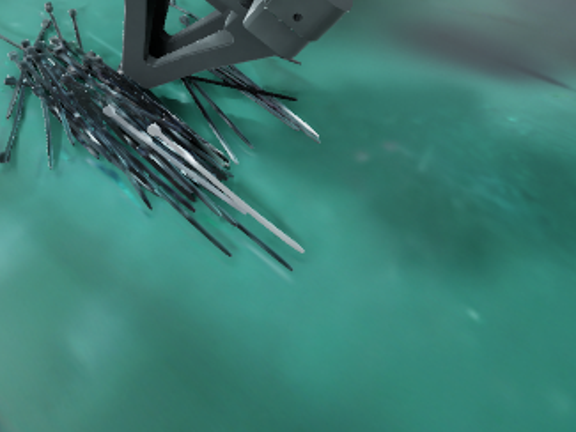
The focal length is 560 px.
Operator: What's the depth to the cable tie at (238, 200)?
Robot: 7.8 inches
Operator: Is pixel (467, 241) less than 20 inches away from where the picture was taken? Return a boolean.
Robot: true
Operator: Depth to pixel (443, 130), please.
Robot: 9.6 inches
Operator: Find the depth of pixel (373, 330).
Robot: 7.0 inches
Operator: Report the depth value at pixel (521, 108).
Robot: 10.2 inches
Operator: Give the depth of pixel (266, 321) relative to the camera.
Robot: 6.8 inches
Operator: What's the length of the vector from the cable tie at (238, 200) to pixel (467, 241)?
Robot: 3.1 inches
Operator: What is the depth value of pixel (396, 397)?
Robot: 6.5 inches
